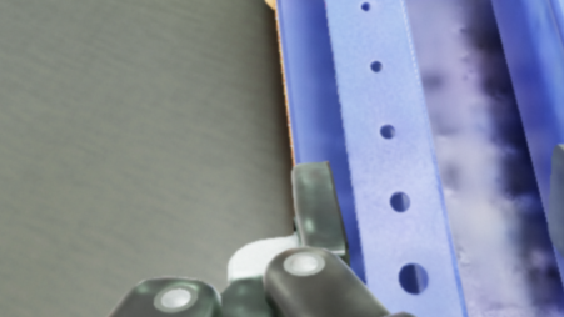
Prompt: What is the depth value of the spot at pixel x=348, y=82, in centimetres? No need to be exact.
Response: 23 centimetres

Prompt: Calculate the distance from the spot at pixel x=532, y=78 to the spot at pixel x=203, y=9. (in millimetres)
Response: 146 millimetres

